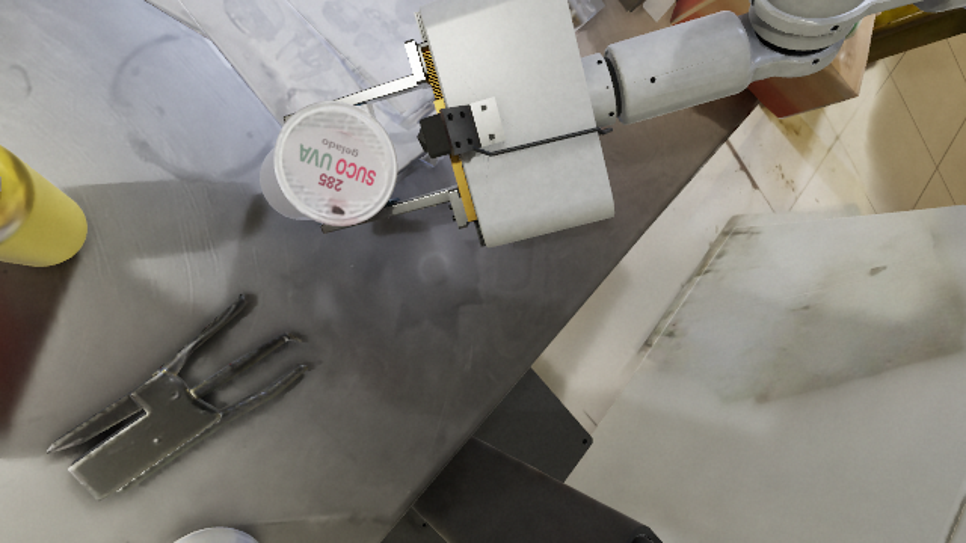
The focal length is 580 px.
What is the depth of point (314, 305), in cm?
48.7
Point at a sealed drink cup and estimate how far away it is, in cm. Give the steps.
Pixel: (338, 183)
Opposite edges: (323, 223), (336, 101)
Size in the image = sqrt((336 - 323)^2 + (223 - 101)^2) = 123 px
Actual size: about 7.4 cm
Depth = focal length * actual size / size in the image = 580 * 7.4 / 123 = 34.9 cm
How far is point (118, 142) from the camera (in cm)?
42.6
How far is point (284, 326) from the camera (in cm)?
47.5
